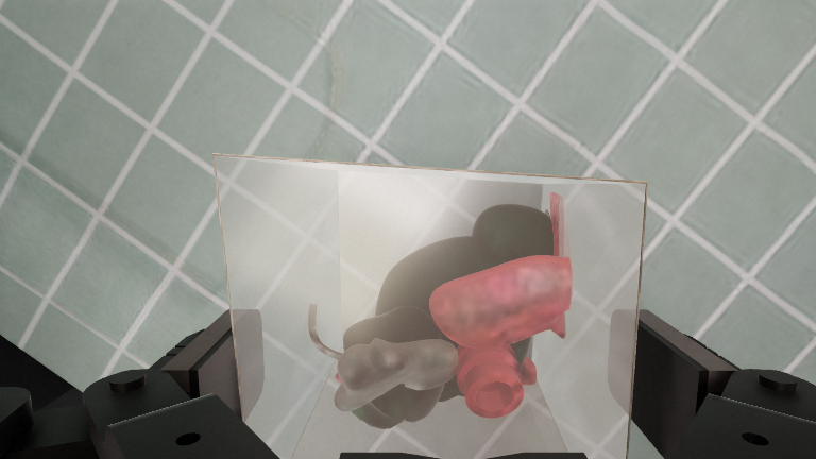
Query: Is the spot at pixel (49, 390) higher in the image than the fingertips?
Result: No.
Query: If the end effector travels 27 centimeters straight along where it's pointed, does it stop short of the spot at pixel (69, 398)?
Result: No.
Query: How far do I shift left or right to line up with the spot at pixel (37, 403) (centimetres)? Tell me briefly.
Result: Maybe 18.7 centimeters left.
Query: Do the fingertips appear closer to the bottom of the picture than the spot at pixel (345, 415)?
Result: No.
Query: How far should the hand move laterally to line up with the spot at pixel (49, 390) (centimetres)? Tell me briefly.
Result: From here, 18.8 centimeters left.
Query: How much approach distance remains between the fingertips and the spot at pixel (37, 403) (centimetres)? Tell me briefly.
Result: 10.5 centimeters more.
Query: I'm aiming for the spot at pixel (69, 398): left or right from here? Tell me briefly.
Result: Going by the photo, left.
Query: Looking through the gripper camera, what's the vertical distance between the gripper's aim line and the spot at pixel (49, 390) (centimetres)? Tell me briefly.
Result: Jog 7.2 centimeters down.
